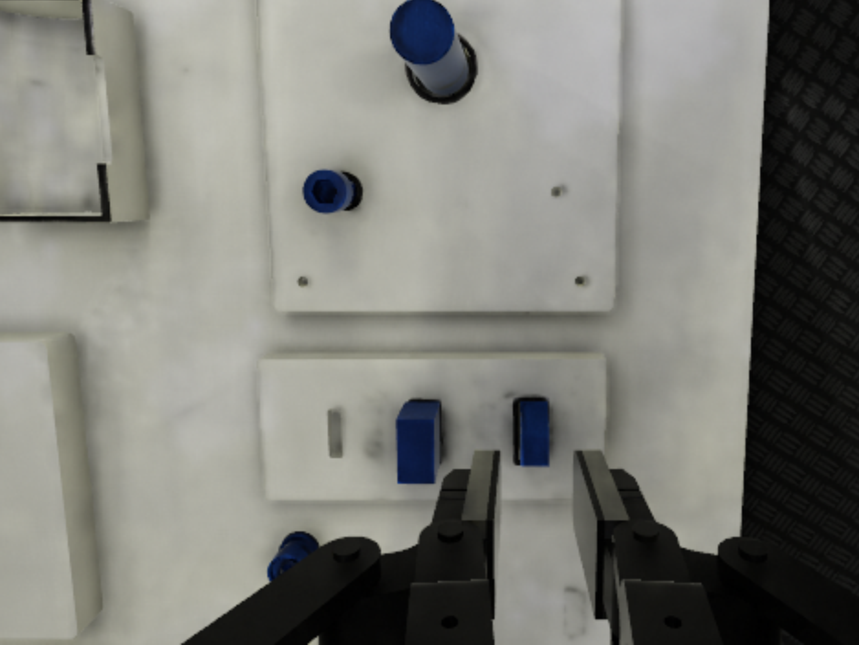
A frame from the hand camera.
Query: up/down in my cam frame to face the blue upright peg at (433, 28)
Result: up
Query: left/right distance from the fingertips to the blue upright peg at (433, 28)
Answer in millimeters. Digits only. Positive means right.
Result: -26
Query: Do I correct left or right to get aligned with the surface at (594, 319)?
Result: right
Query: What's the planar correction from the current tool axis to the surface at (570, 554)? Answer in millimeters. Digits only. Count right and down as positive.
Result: [+15, +54]
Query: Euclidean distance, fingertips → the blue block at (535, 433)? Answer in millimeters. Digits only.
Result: 38
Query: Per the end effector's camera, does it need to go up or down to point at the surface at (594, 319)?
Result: up
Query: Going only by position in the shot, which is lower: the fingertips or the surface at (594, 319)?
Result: the fingertips
